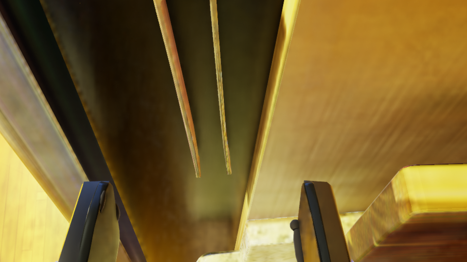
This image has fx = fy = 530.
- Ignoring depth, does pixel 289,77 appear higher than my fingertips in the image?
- Yes.
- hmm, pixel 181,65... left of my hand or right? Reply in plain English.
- For alignment with pixel 181,65, the direction of travel is left.
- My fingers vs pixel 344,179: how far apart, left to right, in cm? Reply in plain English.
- To line the gripper up with pixel 344,179, it needs to move 9.9 cm right.
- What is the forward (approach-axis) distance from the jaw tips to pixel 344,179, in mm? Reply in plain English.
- The remaining forward travel before the fingers are even with pixel 344,179 is 201 mm.
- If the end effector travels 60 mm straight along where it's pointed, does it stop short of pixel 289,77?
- yes
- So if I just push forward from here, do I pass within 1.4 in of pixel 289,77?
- no
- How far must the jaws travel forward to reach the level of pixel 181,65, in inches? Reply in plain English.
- The along-axis distance from the fingertips to pixel 181,65 works out to 5.6 in.
